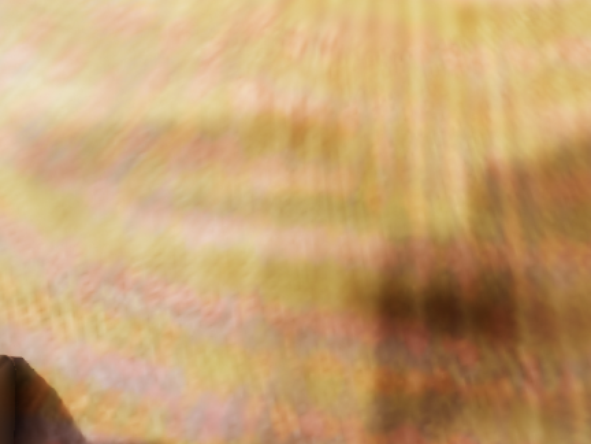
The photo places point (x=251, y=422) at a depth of 10.5 cm.
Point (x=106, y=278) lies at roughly 10.8 cm from the camera.
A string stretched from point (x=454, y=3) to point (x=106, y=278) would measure 5.1 cm.
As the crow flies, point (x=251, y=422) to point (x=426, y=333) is 2.2 cm.
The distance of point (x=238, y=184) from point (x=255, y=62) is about 1.4 cm.
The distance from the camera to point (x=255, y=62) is 11.1 cm.
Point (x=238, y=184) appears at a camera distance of 10.9 cm.
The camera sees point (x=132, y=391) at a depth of 10.6 cm.
